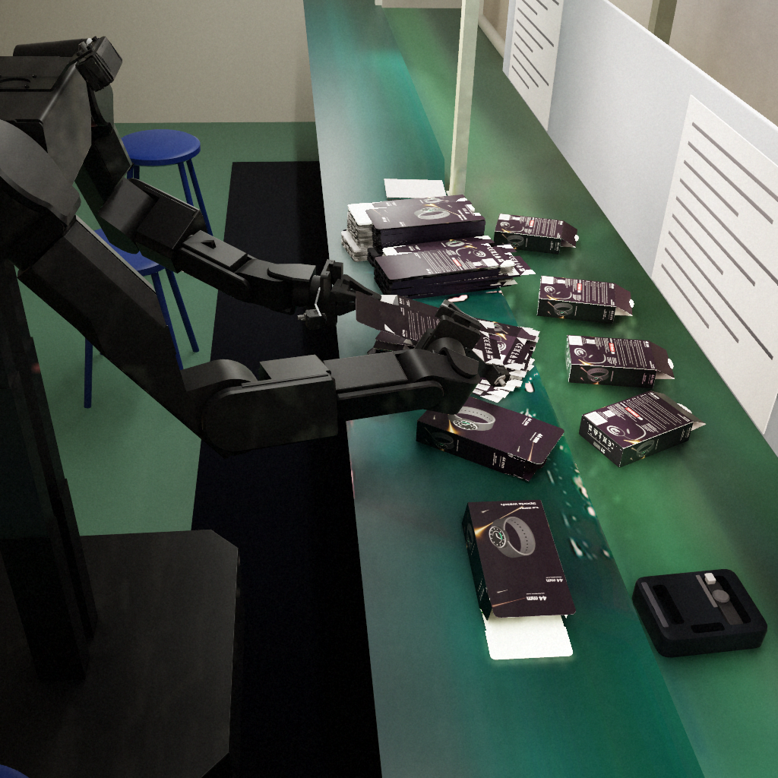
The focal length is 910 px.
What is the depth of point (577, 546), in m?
1.24
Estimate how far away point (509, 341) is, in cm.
159.4
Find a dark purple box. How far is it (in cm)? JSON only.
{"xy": [635, 441], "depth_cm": 144.1}
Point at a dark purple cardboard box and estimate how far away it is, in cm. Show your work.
Position in the image: (532, 588)
Opposite edges: (474, 588), (562, 569)
Span in the image = √((562 - 474)² + (588 - 569)²) = 90 px
Real span ≈ 11.2 cm
Depth = focal length × real span / span in the image = 910 × 11.2 / 90 = 113.2 cm
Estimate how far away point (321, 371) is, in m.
1.13
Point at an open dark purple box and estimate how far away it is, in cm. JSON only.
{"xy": [512, 438], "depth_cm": 135.9}
